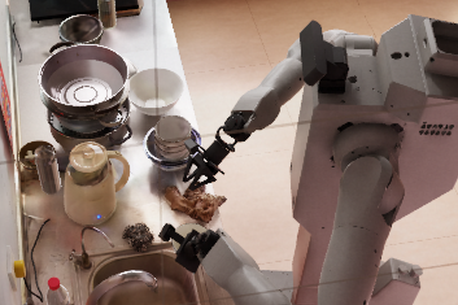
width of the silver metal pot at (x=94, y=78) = 0.3m
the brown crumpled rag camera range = 2.3m
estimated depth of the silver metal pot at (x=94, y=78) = 2.4m
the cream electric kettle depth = 2.2m
